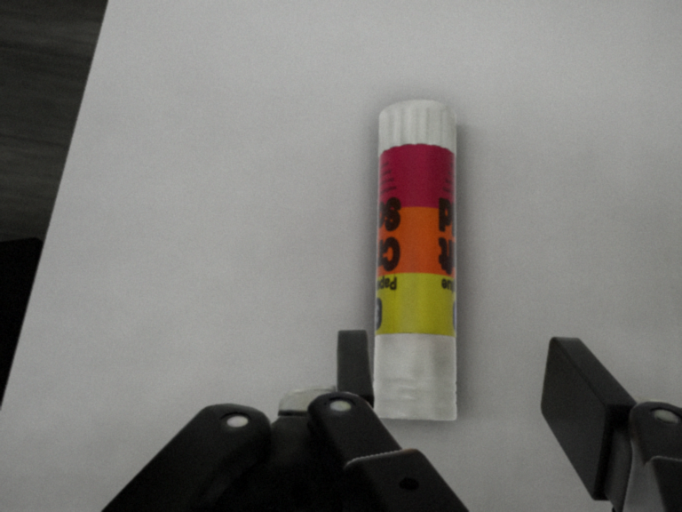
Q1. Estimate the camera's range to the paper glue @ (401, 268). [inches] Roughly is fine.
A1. 9 inches.

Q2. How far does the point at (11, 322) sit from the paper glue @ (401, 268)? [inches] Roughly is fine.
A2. 37 inches.

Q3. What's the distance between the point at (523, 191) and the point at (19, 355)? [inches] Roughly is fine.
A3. 8 inches.

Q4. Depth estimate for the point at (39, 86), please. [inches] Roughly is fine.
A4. 46 inches.

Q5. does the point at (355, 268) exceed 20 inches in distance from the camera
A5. No.

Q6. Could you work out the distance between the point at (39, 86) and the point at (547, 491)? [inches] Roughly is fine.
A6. 47 inches.

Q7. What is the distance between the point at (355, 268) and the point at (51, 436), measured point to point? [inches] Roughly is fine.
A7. 5 inches.

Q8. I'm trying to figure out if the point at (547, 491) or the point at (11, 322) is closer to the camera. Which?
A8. The point at (547, 491).

